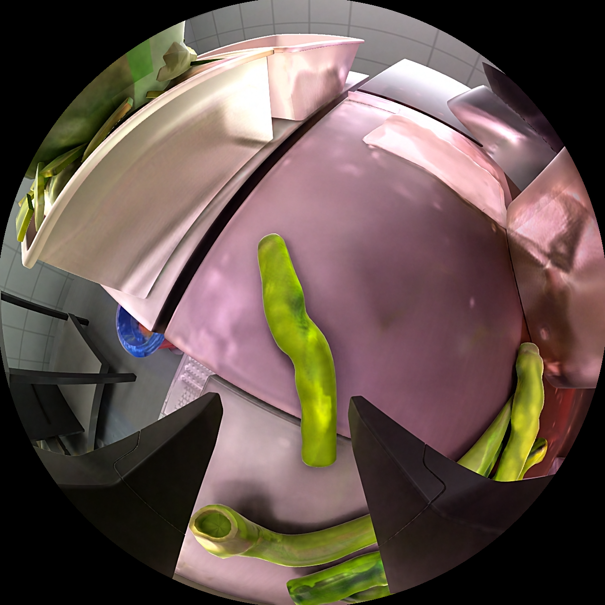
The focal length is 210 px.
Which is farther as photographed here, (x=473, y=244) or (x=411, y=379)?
(x=473, y=244)

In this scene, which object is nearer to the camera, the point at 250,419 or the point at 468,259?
the point at 250,419

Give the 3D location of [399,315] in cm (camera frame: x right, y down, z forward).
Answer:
(6.8, 0.9, 13.6)

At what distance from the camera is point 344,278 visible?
0.470 ft

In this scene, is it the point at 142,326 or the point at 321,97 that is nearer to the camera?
the point at 321,97

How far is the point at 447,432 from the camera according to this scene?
11.3cm

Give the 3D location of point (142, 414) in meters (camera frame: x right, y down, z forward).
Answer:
(-0.926, 0.647, 0.843)

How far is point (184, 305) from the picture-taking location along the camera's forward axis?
14.0cm

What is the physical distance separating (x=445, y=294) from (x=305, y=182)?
152 millimetres

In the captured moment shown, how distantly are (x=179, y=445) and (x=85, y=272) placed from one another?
12.2 cm

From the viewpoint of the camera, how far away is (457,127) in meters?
0.211

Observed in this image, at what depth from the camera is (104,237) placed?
8.4cm

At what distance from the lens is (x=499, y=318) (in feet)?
0.438

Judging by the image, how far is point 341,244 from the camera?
150 mm

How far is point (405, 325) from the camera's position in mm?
135

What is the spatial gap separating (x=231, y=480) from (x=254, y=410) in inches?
2.53

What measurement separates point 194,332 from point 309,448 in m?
0.108

